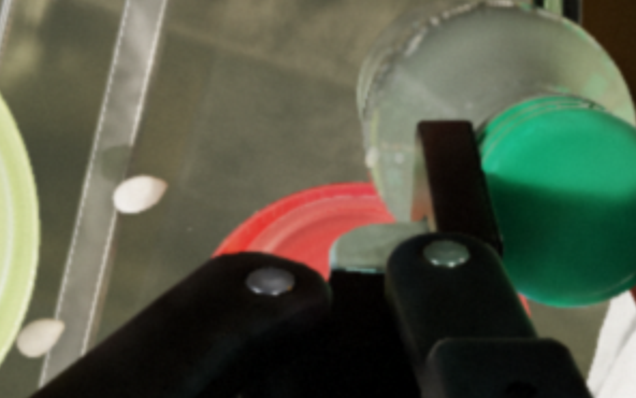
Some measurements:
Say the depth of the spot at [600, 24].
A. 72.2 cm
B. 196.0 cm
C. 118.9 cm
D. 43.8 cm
D
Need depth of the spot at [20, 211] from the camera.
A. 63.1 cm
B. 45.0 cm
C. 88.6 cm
B
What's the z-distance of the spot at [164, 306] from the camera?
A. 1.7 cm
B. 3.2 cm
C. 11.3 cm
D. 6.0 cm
C
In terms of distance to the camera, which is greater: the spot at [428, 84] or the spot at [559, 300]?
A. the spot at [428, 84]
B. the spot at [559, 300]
A
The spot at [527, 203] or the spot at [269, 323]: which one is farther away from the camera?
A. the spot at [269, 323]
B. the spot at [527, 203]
B
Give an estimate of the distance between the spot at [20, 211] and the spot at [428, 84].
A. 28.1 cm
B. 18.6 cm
A
